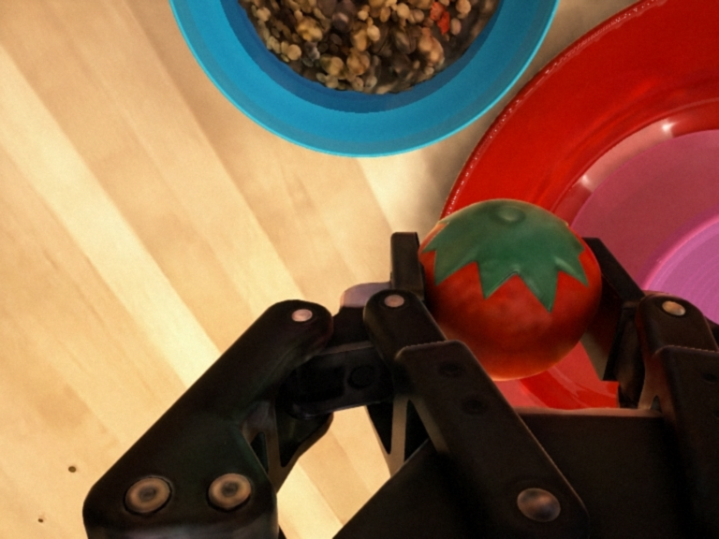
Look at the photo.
**Question:** Distance of point 90,99 from the lens?
A. 13 cm
B. 24 cm
C. 44 cm
**Answer:** B

**Question:** At what distance from the camera does point 175,59 appear?
A. 24 cm
B. 16 cm
**Answer:** A

**Question:** Depth of point 625,94 from the viewer?
A. 23 cm
B. 5 cm
C. 11 cm
**Answer:** A

**Question:** If you measured straight from point 625,94 to point 436,531 with a ruler, what would you get?
A. 12 cm
B. 4 cm
C. 21 cm
D. 7 cm
**Answer:** C

